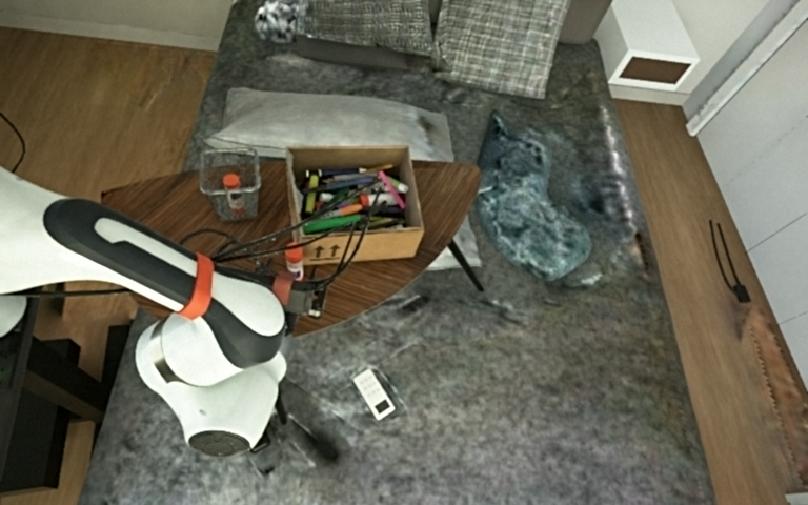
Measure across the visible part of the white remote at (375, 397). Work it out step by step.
Actual size ≈ 12.7 cm
Edge pixels: (360, 373), (386, 414)
Apparent size = √((386 − 360)² + (414 − 373)²) = 49 px
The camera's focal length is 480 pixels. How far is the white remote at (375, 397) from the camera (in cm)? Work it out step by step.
Distance = focal length × actual size ÷ apparent size = 480 × 12.7 ÷ 49 = 124.4 cm
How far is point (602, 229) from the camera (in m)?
1.738
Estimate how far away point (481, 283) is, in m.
1.537
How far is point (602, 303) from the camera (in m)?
1.581
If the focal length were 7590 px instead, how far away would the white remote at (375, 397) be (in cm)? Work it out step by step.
Distance = focal length × actual size ÷ apparent size = 7590 × 12.7 ÷ 49 = 1967.2 cm
